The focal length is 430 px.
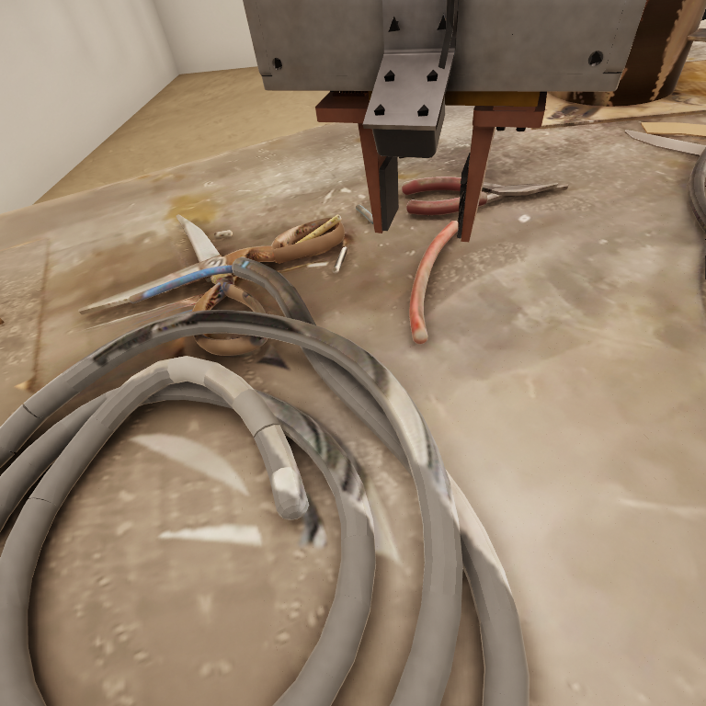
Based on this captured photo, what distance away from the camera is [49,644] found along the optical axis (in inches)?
6.35

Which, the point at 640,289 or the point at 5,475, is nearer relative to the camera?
the point at 5,475

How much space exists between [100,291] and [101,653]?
0.24 m

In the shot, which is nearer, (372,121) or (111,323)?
(372,121)

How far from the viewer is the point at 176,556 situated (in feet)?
0.58

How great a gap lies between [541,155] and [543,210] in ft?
0.29

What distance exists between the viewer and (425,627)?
5.32 inches

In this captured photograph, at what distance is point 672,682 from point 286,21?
27.1cm

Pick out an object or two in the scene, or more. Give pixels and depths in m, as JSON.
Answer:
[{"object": "grey knife blade", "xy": [676, 146], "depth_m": 0.353}, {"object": "beige strip", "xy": [667, 126], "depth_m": 0.378}, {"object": "red handled pliers", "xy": [497, 191], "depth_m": 0.326}]

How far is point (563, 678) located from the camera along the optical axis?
139 millimetres

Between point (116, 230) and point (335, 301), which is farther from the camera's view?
point (116, 230)

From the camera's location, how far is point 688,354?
217 millimetres

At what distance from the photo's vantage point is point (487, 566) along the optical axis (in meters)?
0.15

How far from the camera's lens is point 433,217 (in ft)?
1.07

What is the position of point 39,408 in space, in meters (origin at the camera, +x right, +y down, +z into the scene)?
(-0.162, 0.029, 0.219)

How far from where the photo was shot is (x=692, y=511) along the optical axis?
0.550 ft

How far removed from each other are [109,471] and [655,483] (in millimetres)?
247

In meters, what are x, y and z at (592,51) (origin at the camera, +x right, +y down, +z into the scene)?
(0.083, -0.104, 0.146)
